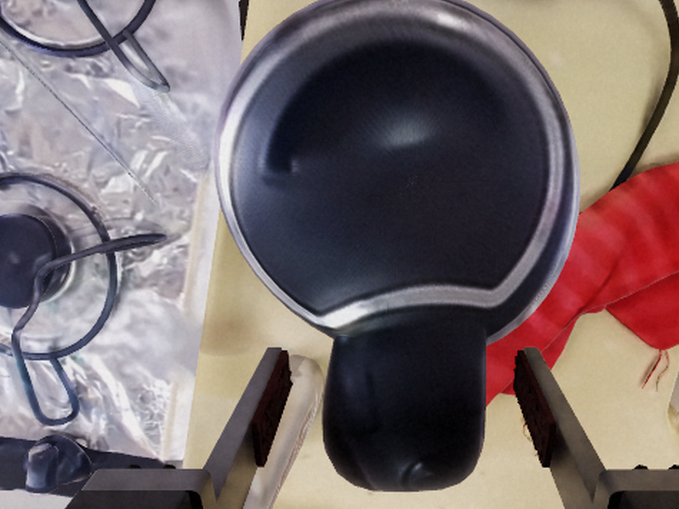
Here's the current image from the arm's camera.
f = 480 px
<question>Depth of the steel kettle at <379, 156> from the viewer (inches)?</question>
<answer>It's about 4.4 in away.</answer>
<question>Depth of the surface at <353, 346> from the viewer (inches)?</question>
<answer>It's about 5.0 in away.</answer>
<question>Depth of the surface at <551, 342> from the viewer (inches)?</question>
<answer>It's about 11.7 in away.</answer>
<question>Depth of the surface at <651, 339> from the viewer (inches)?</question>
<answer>It's about 12.1 in away.</answer>
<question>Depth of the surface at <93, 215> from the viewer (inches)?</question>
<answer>It's about 15.6 in away.</answer>
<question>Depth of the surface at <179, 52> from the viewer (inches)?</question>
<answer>It's about 14.9 in away.</answer>
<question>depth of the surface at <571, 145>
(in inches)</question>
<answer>The camera is 4.9 in from the surface at <571, 145>.</answer>
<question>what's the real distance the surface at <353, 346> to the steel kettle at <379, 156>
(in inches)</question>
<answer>2.0 in or so.</answer>
